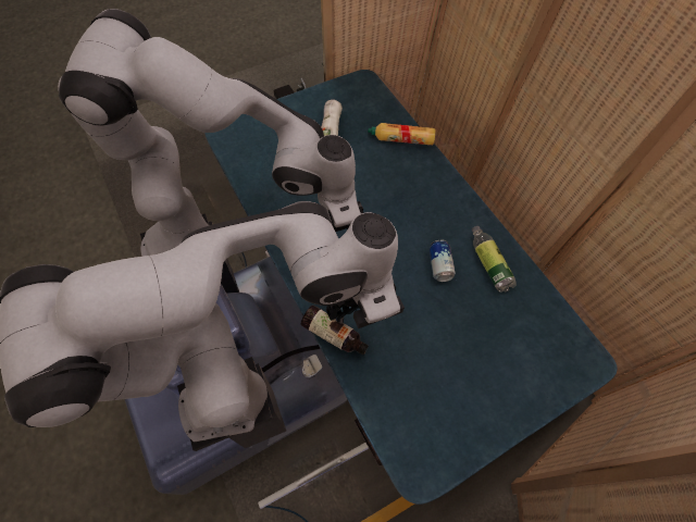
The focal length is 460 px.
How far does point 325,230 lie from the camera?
29.24 inches

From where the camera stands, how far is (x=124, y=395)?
724 mm

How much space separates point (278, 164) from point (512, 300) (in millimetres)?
820

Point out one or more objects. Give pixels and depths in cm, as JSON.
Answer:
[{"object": "yellow bottle", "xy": [390, 135], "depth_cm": 160.3}, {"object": "brown bottle", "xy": [332, 327], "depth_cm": 124.2}]

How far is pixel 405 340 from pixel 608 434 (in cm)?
73.6

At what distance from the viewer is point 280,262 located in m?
1.402

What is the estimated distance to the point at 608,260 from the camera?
1.544 metres

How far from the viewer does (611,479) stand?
3.840 feet

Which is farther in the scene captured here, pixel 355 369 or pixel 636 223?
pixel 636 223

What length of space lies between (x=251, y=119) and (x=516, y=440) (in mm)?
1357

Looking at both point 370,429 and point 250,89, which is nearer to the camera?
point 250,89

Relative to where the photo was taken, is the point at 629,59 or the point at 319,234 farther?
the point at 629,59

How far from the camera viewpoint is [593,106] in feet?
4.375

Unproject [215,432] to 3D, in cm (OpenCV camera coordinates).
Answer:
(-32.1, 41.6, 110.9)

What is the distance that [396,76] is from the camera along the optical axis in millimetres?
2006

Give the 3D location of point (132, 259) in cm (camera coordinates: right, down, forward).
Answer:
(-27.8, -0.2, 58.8)

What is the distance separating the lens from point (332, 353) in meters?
1.272

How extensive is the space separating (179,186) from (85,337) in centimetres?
60.8
